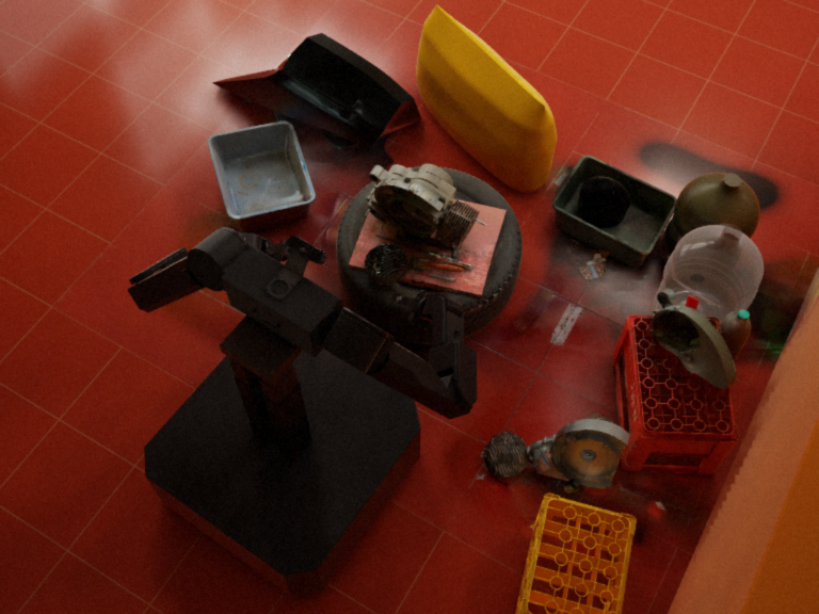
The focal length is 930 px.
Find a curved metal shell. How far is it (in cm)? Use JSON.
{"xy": [701, 351], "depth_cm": 264.5}
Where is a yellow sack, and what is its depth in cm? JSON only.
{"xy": [510, 130], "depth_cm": 315.9}
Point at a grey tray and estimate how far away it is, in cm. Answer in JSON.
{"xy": [277, 174], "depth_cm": 338.9}
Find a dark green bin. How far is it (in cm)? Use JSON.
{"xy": [645, 231], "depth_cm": 327.5}
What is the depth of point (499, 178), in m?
3.371
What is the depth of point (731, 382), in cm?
262.8
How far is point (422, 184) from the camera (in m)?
2.717
